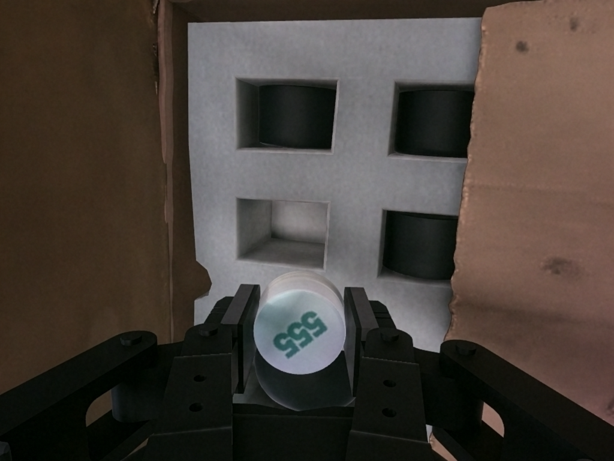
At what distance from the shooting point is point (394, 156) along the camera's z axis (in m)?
0.217

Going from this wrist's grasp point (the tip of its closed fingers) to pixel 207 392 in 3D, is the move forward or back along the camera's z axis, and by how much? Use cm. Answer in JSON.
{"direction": "back", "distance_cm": 7.4}

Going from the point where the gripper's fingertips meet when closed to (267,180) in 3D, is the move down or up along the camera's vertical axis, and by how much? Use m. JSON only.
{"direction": "up", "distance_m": 0.060}

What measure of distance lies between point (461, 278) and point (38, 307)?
191mm

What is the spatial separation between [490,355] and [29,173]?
171mm

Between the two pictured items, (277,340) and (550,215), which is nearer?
(277,340)

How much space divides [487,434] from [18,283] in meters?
0.169

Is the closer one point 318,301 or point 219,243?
point 318,301

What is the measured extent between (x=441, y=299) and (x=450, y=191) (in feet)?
0.194

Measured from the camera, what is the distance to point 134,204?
0.220 meters

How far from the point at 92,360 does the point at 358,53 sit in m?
0.183

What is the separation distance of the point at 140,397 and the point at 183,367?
0.028 meters

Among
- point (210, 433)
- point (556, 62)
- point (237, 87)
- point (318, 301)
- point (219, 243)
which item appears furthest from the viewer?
point (219, 243)

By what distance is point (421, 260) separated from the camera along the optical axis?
0.226m

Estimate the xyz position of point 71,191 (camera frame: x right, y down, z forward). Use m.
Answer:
(-0.102, -0.017, 0.179)

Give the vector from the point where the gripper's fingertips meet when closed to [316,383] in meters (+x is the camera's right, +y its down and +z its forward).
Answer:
(0.009, 0.070, 0.123)

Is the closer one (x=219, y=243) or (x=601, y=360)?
(x=601, y=360)

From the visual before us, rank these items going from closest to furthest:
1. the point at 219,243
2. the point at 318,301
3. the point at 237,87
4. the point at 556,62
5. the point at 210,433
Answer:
1. the point at 210,433
2. the point at 318,301
3. the point at 556,62
4. the point at 237,87
5. the point at 219,243

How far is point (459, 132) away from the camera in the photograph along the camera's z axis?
8.40 inches

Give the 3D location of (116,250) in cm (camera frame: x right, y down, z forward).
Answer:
(-9.7, 1.0, 21.0)

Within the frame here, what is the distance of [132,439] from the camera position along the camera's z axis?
100 mm

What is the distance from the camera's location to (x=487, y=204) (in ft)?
0.649

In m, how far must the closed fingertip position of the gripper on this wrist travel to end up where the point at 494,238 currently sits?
0.109

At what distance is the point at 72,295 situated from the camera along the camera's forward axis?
18.6cm

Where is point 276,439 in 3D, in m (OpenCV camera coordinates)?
(-0.005, 0.037, 0.073)

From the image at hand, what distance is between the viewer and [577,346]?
0.657 ft

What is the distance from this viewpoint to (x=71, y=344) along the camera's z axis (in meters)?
0.188
